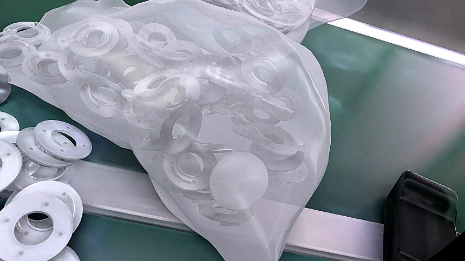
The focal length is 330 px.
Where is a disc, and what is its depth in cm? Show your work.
Location: (6, 236)
Endpoints: (16, 199), (47, 260)
Apparent size = √((47 - 16)² + (260 - 199)²) = 68 px
True size ≈ 4.6 cm
Distance = focal length × true size / apparent size = 330 × 4.6 / 68 = 22.3 cm
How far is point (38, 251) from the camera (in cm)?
20.8
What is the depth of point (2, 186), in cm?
22.6
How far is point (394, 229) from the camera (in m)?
0.307
